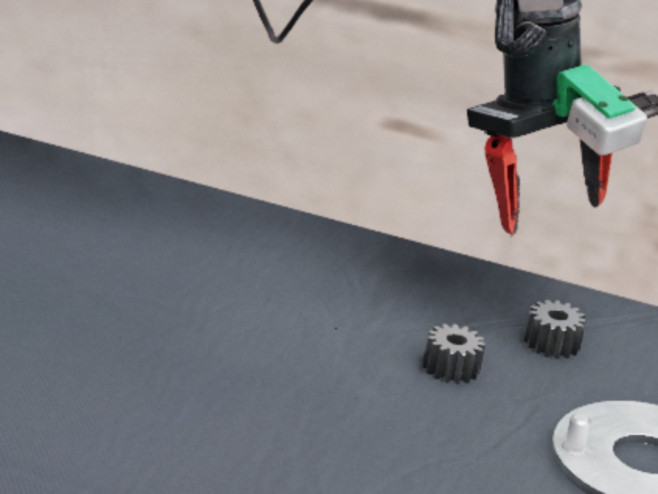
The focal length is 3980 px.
Is distance camera to the gear at (550, 337) smaller than 2 m? Yes or no? No.
How far is the spot at pixel (379, 331) from me, looking through this camera? 2.94 m.
Please tell me the depth of the spot at pixel (340, 342) as seen from the camera. 2.91 m.
Please report the distance between the lens and the spot at pixel (290, 340). 2.90 m.
The spot at pixel (69, 378) — depth? 2.81 m.
